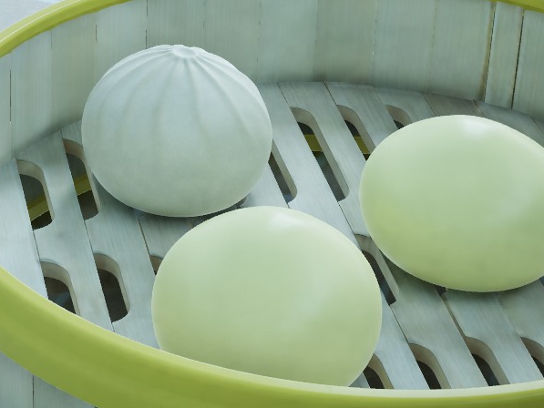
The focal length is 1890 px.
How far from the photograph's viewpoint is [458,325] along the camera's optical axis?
0.467 meters

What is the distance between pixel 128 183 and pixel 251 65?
9.3 centimetres

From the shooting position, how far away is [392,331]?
0.463m

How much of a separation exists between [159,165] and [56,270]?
38 millimetres

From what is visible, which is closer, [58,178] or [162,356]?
[162,356]

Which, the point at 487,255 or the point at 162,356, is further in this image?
the point at 487,255

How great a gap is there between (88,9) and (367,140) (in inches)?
3.53

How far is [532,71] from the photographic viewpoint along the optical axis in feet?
1.828

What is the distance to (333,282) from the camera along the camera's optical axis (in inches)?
16.63

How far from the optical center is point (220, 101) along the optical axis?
0.490 m

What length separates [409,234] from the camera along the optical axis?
46.8 cm

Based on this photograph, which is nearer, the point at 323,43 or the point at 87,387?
the point at 87,387

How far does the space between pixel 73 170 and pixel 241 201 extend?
0.051m

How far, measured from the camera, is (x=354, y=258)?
43.3 centimetres

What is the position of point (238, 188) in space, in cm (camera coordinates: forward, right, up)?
(49.7, -0.9, 0.4)

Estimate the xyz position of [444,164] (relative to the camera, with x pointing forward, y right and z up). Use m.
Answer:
(0.469, 0.043, 0.010)

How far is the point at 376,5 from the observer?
564 millimetres

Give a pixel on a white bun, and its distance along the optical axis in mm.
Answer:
(174,141), 484 mm
